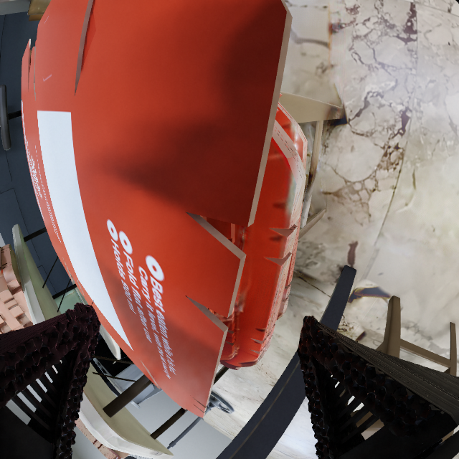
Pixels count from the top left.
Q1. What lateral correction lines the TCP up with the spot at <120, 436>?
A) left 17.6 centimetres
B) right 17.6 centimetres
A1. A

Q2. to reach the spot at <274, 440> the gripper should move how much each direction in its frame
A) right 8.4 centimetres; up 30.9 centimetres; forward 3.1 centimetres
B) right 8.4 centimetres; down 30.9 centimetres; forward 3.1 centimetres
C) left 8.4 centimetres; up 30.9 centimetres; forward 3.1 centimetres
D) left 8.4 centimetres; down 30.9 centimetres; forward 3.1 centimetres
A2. B

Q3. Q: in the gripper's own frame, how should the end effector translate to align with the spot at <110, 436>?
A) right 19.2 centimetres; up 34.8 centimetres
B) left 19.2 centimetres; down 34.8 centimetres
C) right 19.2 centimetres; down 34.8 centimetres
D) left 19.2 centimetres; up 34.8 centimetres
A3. B

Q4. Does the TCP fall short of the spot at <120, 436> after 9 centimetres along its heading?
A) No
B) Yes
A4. A

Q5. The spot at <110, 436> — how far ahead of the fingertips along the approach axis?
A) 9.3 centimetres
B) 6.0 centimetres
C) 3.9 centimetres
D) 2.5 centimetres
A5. C

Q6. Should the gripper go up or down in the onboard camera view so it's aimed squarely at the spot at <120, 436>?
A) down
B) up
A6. A

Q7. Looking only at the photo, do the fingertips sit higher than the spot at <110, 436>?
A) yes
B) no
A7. A

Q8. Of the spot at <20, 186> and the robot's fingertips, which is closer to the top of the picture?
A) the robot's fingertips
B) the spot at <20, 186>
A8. B

